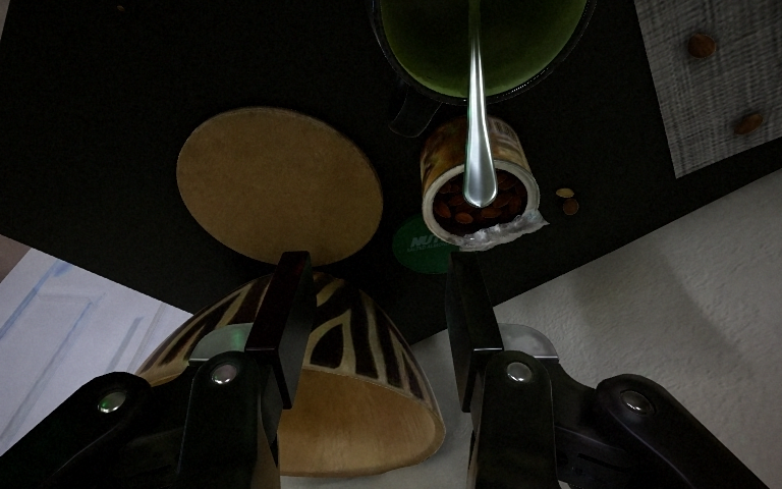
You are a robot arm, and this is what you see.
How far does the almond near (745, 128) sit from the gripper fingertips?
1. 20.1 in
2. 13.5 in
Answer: 2
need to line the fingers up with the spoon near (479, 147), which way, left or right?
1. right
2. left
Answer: 1
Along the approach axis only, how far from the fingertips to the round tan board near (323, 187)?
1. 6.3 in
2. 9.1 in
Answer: 2
